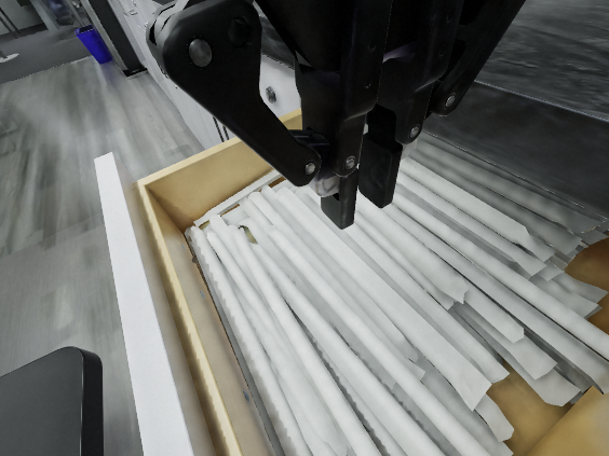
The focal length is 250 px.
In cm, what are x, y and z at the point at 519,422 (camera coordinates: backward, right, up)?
(-17.2, 14.3, -13.1)

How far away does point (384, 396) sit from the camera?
155mm

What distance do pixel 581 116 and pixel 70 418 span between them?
0.974 feet

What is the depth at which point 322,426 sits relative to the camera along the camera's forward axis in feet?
0.498

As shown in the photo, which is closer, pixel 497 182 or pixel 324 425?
pixel 324 425

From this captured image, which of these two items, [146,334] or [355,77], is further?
[146,334]

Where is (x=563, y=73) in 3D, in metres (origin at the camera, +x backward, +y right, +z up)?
(-0.147, 0.136, 0.081)

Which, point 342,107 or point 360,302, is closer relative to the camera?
point 342,107

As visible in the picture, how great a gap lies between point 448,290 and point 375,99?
0.539 feet

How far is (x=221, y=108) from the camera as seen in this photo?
0.205 feet

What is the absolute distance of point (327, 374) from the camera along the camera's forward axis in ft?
0.516

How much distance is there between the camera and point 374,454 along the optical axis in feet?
0.425

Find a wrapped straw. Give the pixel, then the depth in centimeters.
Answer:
(395, 305), 18.9 centimeters

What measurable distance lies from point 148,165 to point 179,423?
6.396ft

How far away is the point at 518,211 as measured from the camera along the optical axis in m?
0.197

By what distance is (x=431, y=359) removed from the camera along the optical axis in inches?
6.62

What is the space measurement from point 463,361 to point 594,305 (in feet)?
0.346

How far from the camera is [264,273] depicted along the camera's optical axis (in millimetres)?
212
